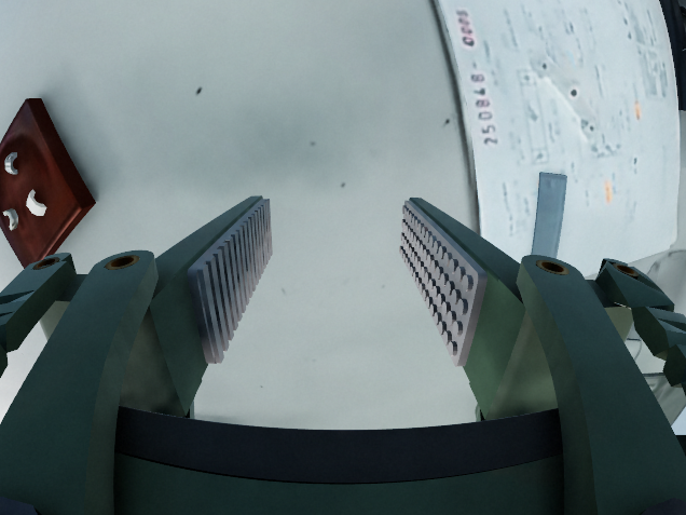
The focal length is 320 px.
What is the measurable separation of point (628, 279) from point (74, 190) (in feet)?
0.845

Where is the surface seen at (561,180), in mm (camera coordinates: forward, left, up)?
(171, -139, 50)

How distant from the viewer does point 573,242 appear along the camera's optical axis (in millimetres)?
189

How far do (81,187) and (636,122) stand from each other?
0.396 metres

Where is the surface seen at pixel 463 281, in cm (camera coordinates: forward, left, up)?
(6.0, -2.3, -0.4)

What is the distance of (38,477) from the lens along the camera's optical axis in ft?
0.033

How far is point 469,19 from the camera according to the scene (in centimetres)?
14.1

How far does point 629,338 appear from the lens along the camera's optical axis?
224mm

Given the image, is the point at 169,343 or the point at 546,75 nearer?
the point at 169,343

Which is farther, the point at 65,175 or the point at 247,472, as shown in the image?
the point at 65,175

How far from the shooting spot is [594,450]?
14 millimetres

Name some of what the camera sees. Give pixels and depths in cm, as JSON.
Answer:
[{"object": "brown wooden block", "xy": [47, 162], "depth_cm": 14.7}, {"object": "flat blue-grey plate", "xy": [551, 216], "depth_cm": 17.9}]

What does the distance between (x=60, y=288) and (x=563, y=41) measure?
257 mm

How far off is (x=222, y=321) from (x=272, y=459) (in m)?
0.049

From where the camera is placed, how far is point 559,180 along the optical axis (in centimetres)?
17.1

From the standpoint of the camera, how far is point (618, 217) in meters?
0.182

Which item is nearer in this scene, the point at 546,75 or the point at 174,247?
the point at 174,247

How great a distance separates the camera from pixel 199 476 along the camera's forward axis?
18 mm
